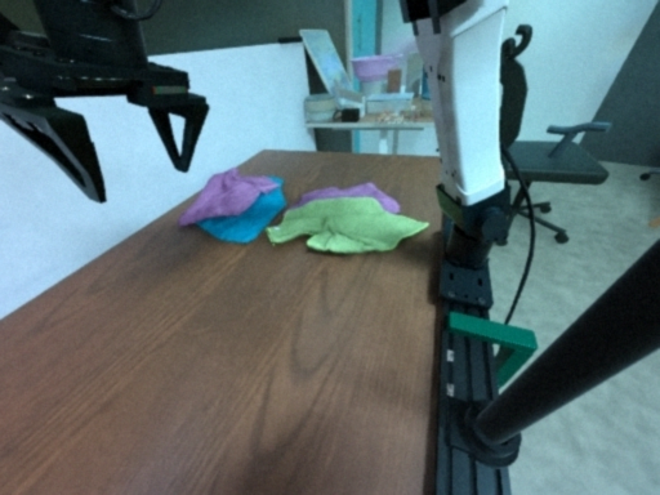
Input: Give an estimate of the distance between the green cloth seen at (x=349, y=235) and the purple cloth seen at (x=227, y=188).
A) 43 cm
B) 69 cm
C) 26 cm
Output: A
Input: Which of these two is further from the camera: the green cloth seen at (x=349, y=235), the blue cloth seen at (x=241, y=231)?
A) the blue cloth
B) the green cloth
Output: A
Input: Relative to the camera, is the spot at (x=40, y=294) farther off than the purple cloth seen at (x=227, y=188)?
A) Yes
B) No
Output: B
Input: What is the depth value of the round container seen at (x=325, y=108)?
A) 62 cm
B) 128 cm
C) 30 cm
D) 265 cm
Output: B
